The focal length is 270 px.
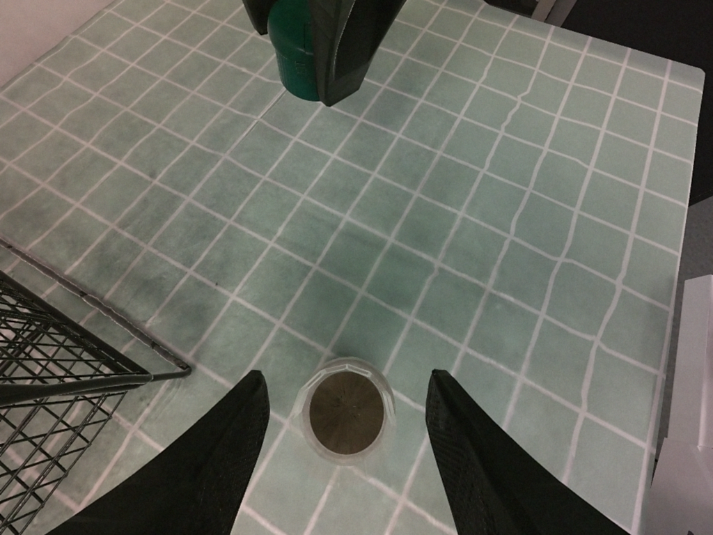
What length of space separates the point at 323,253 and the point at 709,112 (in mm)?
758

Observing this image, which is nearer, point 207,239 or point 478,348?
point 478,348

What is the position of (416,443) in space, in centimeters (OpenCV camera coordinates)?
(3.6, 10.6, 16.0)

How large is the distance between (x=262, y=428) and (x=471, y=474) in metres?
0.066

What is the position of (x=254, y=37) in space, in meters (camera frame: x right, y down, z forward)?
(-0.107, -0.242, 0.279)

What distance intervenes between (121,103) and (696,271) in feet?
5.450

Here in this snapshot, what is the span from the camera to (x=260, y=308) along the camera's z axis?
0.187m

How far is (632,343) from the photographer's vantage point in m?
0.178

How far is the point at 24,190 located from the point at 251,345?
0.235 metres

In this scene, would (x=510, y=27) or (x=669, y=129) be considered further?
(x=510, y=27)

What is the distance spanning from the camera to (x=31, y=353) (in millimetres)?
174

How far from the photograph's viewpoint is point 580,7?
1.436ft

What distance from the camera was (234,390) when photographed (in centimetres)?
8.1

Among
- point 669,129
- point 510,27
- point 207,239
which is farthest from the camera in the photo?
point 510,27

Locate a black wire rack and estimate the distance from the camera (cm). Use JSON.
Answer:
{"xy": [65, 388], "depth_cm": 9.3}

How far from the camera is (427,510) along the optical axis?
5.86 inches

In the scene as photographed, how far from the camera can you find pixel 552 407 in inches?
6.53

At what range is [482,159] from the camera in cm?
22.8
